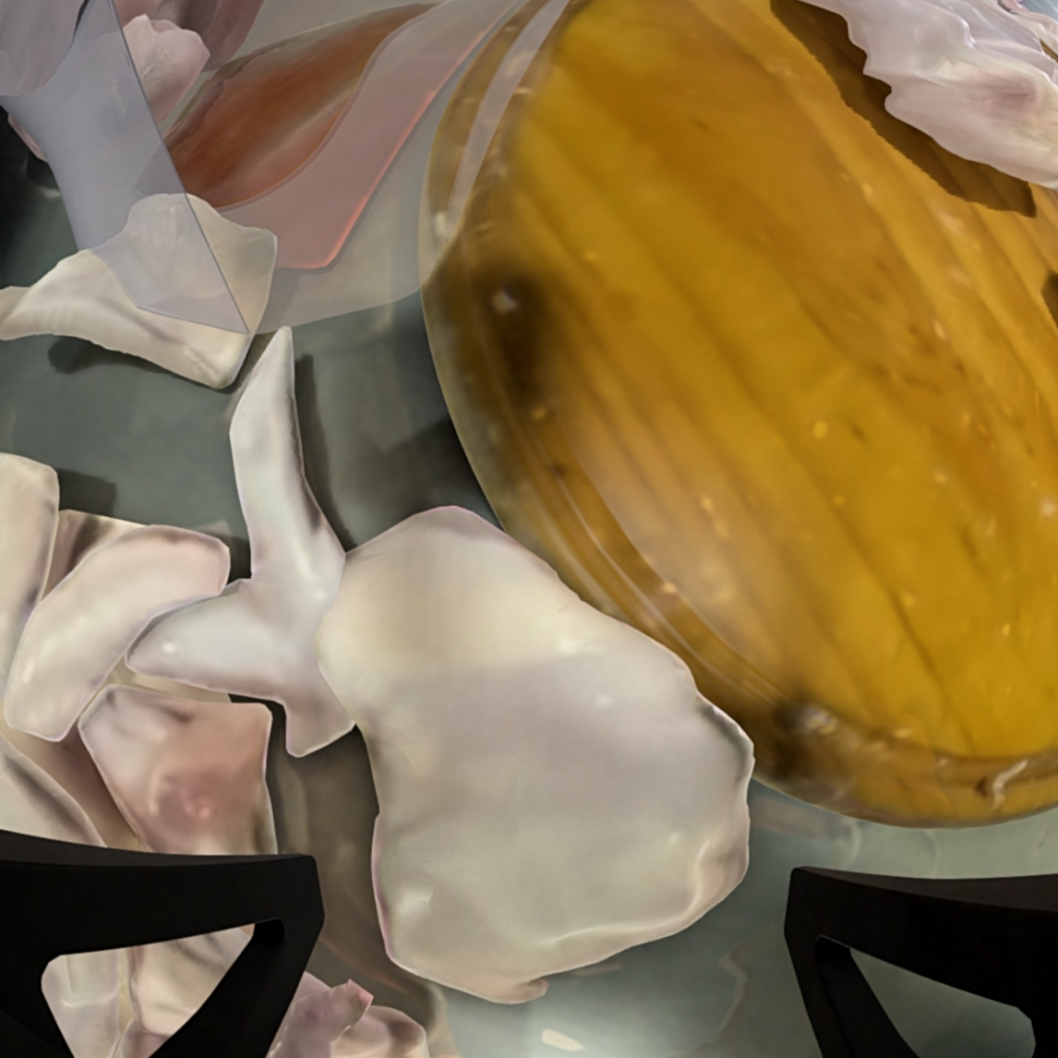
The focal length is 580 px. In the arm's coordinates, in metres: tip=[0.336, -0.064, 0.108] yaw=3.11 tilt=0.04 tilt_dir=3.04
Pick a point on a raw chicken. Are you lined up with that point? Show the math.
Raw chicken: at (455, 696)
Going straight down, the gripper lands at: (551, 848)
Offset right in the picture ≈ -0.016 m
Offset up in the picture ≈ 0.036 m
Picture right, in the arm's axes = (cos(yaw), sin(yaw)) = (cos(3.11), sin(3.11)) = (-1.000, 0.032)
Picture up, in the arm's axes = (-sin(yaw), cos(yaw)) = (-0.032, -1.000)
Move = offset right · picture right + offset up · picture up = -0.016 · (-1.000, 0.032) + 0.036 · (-0.032, -1.000) = (0.015, -0.037) m
Goal = tip + move = (0.336, -0.064) + (0.015, -0.037) = (0.351, -0.101) m
Distance to move = √(0.015² + (-0.037)²) = 0.040 m
Lined up (within 0.02 m)? 0.040 ≥ 0.02, so no
